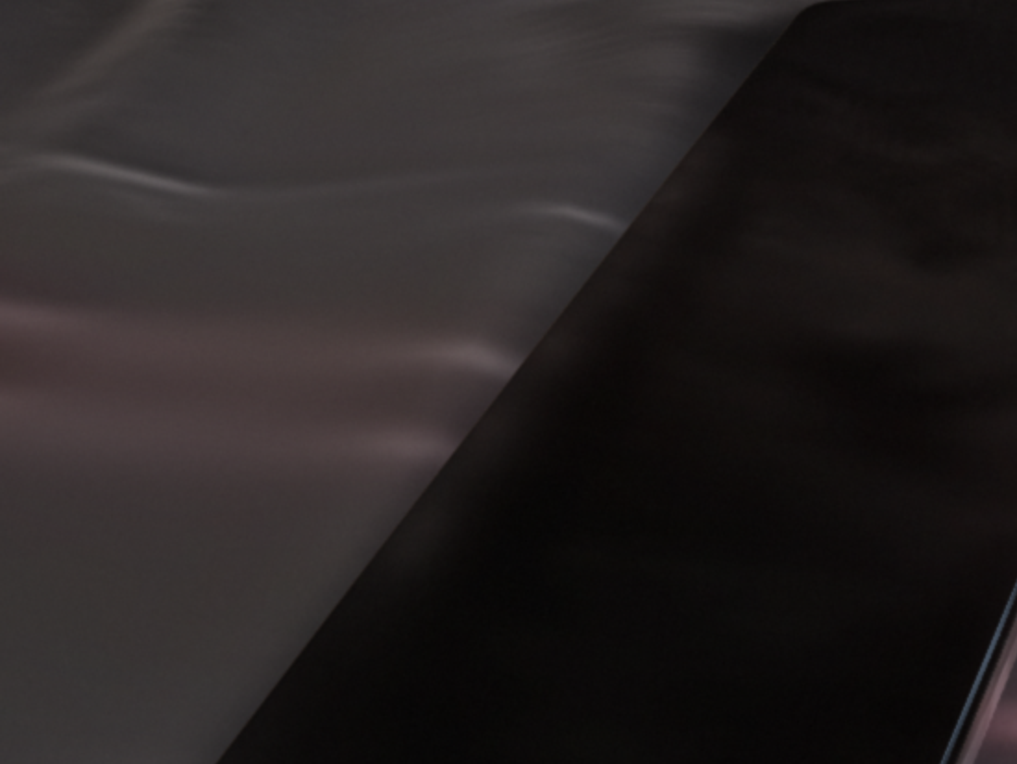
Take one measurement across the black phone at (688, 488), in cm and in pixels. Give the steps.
Real size: about 5.9 cm
Edge pixels: (522, 362), (990, 719)
Apparent size = sqrt((990 - 522)^2 + (719 - 362)^2) = 589 px
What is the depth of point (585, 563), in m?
0.113
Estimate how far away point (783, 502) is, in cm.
11.5
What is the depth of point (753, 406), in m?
0.123
